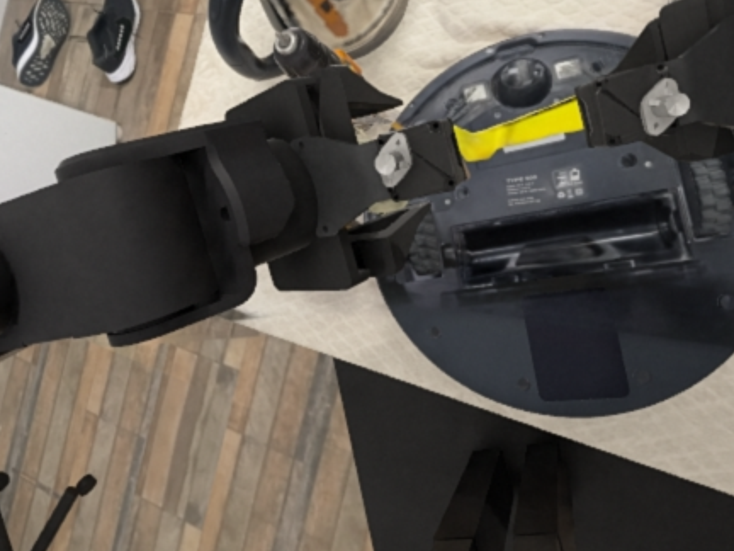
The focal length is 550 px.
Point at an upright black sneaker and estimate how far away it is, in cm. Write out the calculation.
Location: (107, 26)
Endpoints: (90, 29), (135, 34)
Apparent size = √((135 − 90)² + (34 − 29)²) = 45 px
Actual size ≈ 13.1 cm
Distance from the camera = focal length × actual size ÷ apparent size = 550 × 13.1 ÷ 45 = 160.1 cm
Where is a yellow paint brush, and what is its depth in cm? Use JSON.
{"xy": [561, 114], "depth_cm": 33.2}
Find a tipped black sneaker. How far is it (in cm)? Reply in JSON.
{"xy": [43, 39], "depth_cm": 179.7}
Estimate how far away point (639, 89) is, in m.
0.194
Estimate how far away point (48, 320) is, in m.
0.211
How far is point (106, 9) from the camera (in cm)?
168.6
